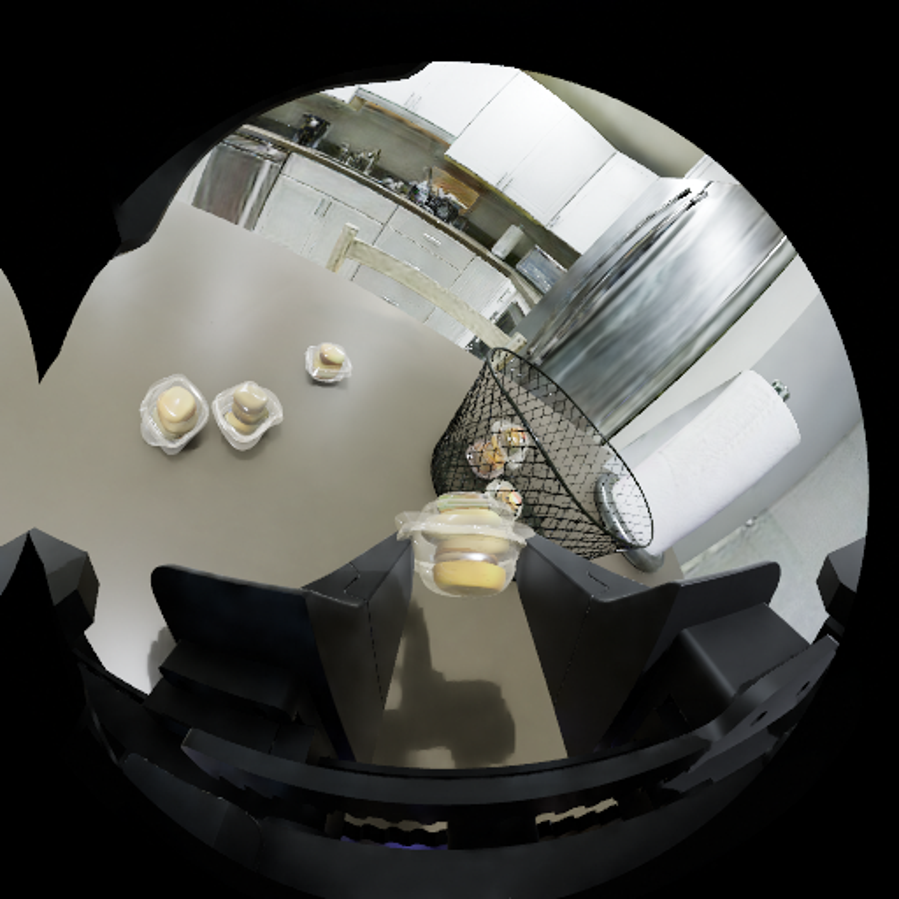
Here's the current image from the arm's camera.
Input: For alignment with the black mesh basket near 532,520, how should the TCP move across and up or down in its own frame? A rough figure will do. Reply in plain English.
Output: Aligning the claw with the black mesh basket near 532,520 in the tool frame takes 8 centimeters to the right and 9 centimeters down.
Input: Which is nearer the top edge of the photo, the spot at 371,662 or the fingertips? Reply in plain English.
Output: The fingertips are closer to the top edge than the spot at 371,662.
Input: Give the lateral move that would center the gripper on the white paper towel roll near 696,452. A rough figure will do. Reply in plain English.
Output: Roughly 32 centimeters to the right for the white paper towel roll near 696,452.
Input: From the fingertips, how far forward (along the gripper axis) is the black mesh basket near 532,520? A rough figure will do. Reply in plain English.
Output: Approx. 21 centimeters.
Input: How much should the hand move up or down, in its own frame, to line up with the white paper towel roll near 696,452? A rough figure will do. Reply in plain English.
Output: For the arm to point straight at the white paper towel roll near 696,452, its up/down shift in the gripper's own frame is 3 centimeters down.
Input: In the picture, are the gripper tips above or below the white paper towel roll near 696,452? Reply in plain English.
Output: The gripper tips appear below the white paper towel roll near 696,452 in the picture.
